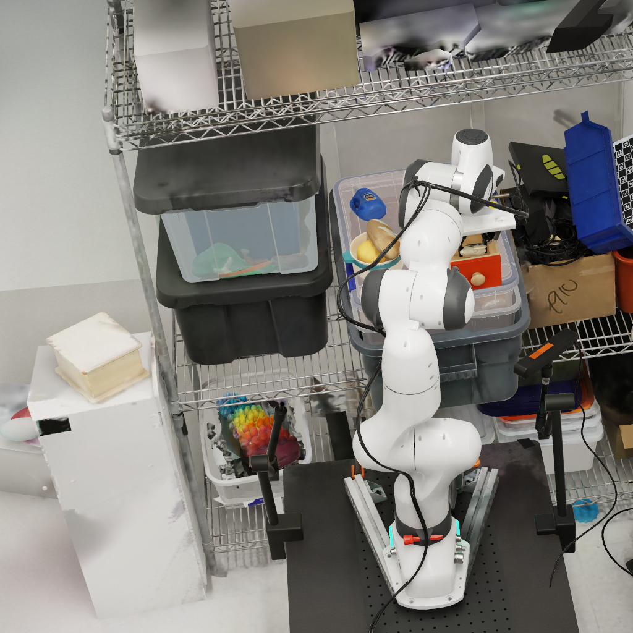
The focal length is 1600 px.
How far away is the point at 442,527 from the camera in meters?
3.316

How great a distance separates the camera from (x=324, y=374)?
400.9 centimetres

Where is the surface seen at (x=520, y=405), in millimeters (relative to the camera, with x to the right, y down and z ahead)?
(548, 238, 4293)

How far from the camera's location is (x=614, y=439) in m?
4.383

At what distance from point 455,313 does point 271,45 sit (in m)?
0.739

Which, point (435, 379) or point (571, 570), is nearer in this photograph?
point (435, 379)

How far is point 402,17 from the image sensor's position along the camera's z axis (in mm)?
3539

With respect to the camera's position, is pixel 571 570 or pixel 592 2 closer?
pixel 592 2

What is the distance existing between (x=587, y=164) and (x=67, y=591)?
1847 mm

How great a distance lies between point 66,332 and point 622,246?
4.489 feet

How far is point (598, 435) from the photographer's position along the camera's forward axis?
13.996ft

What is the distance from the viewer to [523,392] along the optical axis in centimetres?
433.5

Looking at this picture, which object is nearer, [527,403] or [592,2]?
[592,2]

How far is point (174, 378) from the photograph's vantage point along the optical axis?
3934 mm

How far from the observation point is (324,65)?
11.101 feet

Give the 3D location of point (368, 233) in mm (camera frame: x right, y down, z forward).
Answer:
(121, -193, 3709)

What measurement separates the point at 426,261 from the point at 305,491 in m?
0.834

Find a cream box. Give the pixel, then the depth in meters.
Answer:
(95,361), 3.807 meters

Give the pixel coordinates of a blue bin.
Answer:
(601, 230)
